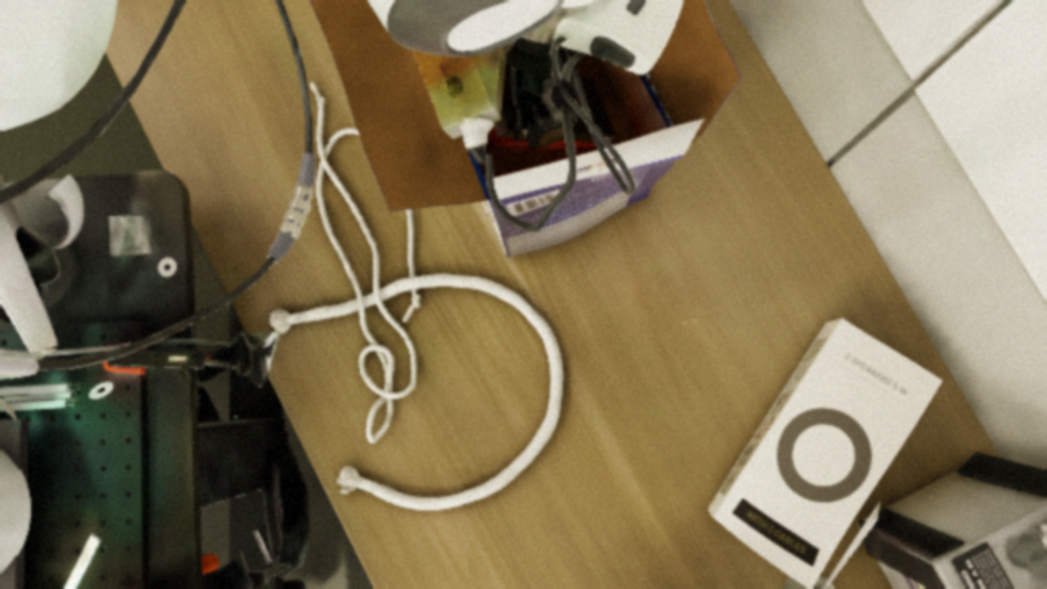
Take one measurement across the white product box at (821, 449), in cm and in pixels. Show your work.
True size ≈ 23.4 cm
Endpoints: (757, 552), (887, 347)
Apparent size = √((887 − 757)² + (552 − 347)²) = 243 px
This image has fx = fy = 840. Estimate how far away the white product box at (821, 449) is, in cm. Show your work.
Distance from the camera = focal length × true size / apparent size = 840 × 23.4 / 243 = 80.9 cm
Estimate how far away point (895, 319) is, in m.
0.87
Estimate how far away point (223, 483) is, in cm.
109.9
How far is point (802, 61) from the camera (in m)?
0.83
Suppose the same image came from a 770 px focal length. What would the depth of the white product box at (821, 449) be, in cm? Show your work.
Distance from the camera = focal length × true size / apparent size = 770 × 23.4 / 243 = 74.1 cm
